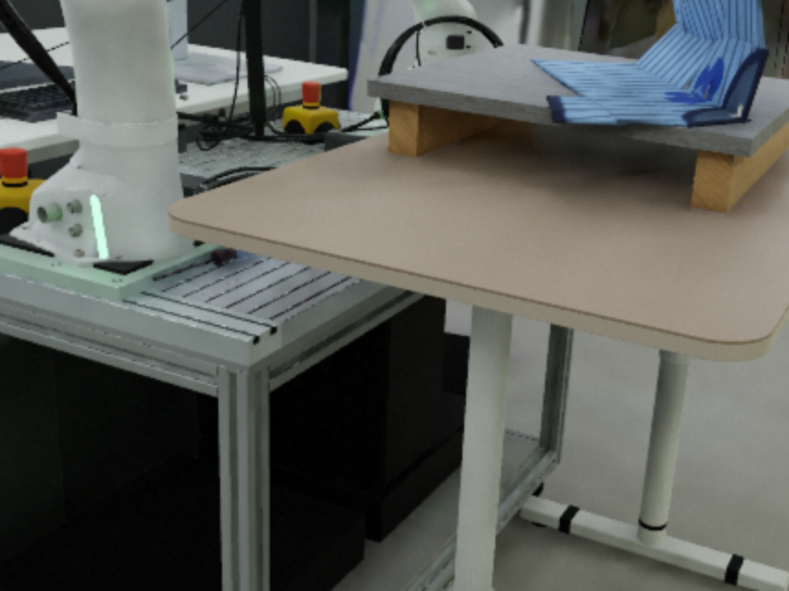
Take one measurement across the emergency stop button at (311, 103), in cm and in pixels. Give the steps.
Real span ≈ 9.6 cm
Edge pixels: (311, 80), (311, 133)
Span in pixels = 133 − 80 = 53 px
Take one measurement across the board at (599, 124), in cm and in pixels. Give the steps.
Real span ≈ 55.3 cm
Edge pixels: (367, 94), (787, 150)
Span in pixels = √((787 − 367)² + (150 − 94)²) = 424 px
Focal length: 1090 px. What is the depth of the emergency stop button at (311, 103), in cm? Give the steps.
Depth = focal length × real span ÷ span in pixels = 1090 × 9.6 ÷ 53 = 197.4 cm
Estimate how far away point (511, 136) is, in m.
1.477
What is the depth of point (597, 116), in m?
1.180
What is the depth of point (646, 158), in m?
1.412
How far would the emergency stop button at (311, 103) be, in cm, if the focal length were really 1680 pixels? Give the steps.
Depth = focal length × real span ÷ span in pixels = 1680 × 9.6 ÷ 53 = 304.3 cm
